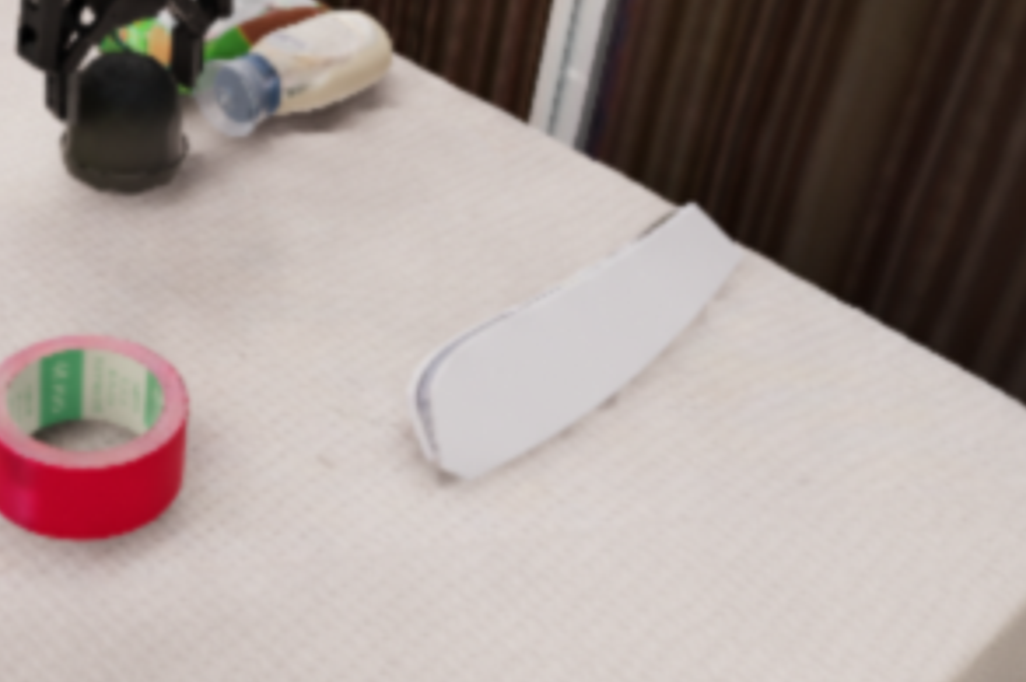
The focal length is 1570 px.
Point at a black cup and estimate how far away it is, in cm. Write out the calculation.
Pixel: (141, 120)
Edges: (122, 49), (122, 174)
Span in the image = 174 - 49 = 125 px
True span ~ 8.1 cm
Distance = focal length * true span / span in the image = 1570 * 8.1 / 125 = 101.7 cm
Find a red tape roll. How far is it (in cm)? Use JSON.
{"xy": [124, 480], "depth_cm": 72.5}
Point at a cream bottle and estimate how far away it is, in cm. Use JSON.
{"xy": [323, 47], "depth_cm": 108.8}
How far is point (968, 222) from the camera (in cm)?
119.0
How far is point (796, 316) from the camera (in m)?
0.956
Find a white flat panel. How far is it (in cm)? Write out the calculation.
Pixel: (646, 299)
Edges: (546, 290), (608, 398)
Span in the image = sqrt((608 - 546)**2 + (398 - 290)**2) = 125 px
True span ~ 6.9 cm
Distance = focal length * true span / span in the image = 1570 * 6.9 / 125 = 86.7 cm
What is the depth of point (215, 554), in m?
0.739
